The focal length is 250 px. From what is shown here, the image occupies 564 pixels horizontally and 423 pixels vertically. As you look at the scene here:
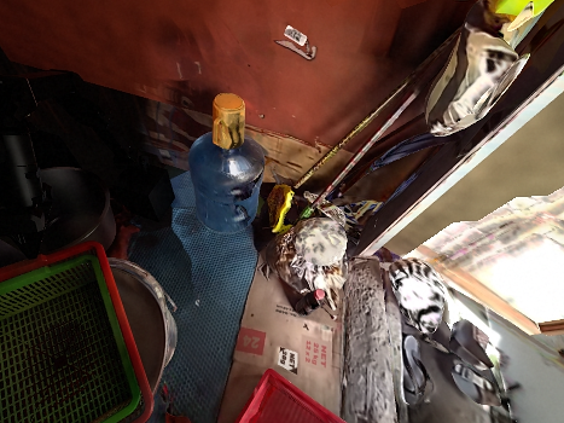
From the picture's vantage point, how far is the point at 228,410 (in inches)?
28.60

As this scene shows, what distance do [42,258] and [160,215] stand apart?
1.931 feet

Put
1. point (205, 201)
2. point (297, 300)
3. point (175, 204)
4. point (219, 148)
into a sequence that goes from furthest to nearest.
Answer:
point (175, 204) > point (297, 300) > point (205, 201) > point (219, 148)

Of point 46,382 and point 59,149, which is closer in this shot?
point 46,382

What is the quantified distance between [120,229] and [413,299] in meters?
1.14

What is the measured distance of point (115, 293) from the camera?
0.44m

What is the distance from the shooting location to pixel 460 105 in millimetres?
460

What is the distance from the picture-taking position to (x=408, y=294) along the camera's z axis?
2.829ft

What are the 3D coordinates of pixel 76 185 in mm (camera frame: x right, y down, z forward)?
(-777, -95, 902)

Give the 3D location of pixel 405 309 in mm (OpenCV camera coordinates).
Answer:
(429, 350, 883)

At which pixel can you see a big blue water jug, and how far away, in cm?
(217, 183), 77.5 cm

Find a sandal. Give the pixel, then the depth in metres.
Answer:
(418, 370), 0.866 metres

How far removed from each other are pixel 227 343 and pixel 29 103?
2.615 feet

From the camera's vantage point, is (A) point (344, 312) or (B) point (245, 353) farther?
(A) point (344, 312)

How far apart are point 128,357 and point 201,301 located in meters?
0.49

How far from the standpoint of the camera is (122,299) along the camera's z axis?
541 millimetres

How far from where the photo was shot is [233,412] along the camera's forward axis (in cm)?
72.6

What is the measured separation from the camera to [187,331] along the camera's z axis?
826 millimetres

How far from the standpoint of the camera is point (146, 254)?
3.099 feet
